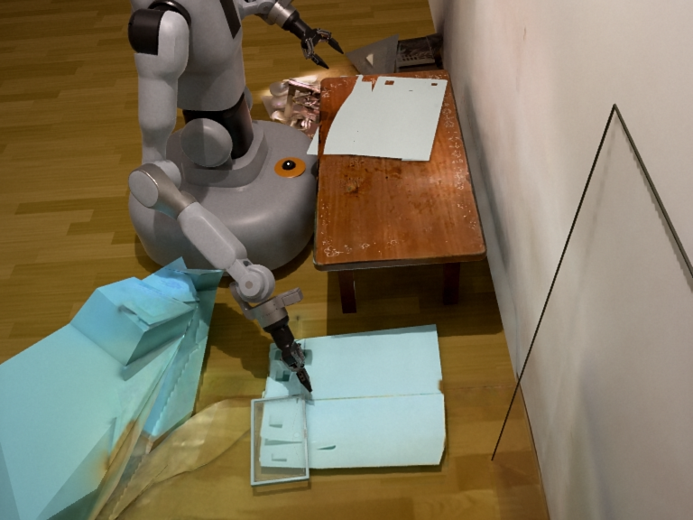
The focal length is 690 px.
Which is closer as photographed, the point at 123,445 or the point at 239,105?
the point at 123,445

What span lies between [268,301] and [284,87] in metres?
1.189

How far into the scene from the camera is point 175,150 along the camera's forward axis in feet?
7.135

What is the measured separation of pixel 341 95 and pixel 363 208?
0.554 metres

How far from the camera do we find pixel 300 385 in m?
1.801

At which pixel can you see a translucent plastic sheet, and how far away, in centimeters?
(179, 450), 170.8 centimeters

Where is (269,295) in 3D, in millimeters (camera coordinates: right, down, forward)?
(-187, 86, 1681)

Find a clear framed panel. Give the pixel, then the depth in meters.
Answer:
(272, 445), 1.672 meters

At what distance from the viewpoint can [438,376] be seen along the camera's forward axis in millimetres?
1787

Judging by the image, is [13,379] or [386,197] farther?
[386,197]

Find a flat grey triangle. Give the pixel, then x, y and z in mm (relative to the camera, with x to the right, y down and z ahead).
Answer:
(375, 55), at (122, -848, 2880)

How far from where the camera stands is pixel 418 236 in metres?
1.737

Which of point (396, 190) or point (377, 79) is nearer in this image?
point (396, 190)

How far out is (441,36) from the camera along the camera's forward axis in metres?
2.848

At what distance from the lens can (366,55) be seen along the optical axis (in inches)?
114.59

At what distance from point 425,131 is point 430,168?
164mm

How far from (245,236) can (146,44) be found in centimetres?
59.4

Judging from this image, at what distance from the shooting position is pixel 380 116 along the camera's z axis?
2098mm

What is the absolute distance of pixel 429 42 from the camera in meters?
2.817

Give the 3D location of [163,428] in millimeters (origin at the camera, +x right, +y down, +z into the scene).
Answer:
(-456, 420, 1732)
